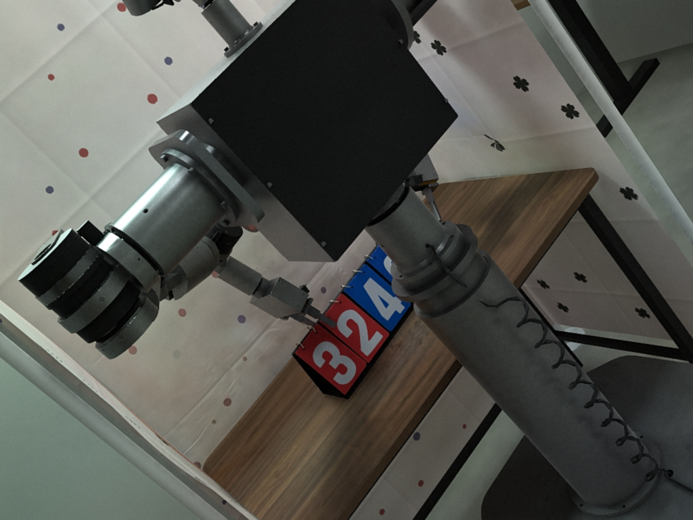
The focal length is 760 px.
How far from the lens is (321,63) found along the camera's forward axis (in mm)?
1078

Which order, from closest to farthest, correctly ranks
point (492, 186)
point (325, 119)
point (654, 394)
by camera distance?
1. point (325, 119)
2. point (654, 394)
3. point (492, 186)

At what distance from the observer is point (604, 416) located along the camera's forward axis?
137.2cm

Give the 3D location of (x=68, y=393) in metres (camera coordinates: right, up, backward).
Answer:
(-0.379, -0.183, -1.044)

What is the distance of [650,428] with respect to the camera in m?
1.52

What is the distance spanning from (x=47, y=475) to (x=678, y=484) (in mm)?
2067

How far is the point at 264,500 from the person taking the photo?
154.4 centimetres

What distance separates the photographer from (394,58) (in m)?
1.14

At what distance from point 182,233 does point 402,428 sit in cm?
61.4

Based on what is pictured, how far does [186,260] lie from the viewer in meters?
1.39

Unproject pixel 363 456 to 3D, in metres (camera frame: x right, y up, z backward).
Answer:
(0.031, -0.367, -1.428)

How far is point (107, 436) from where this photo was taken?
1.07 metres

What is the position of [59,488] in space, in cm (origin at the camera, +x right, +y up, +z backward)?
(-98.8, -78.8, -263.5)

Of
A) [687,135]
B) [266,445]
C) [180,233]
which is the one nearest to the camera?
[180,233]

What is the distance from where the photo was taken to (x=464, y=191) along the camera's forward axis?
6.520 feet

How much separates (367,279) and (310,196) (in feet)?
2.09

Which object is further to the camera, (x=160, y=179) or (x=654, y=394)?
(x=654, y=394)

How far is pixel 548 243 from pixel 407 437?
492 millimetres

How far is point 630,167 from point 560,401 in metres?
1.93

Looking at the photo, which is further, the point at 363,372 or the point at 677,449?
the point at 363,372

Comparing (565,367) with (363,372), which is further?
(363,372)

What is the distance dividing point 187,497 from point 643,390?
98.4 centimetres

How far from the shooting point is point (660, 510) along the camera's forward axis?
137.2cm
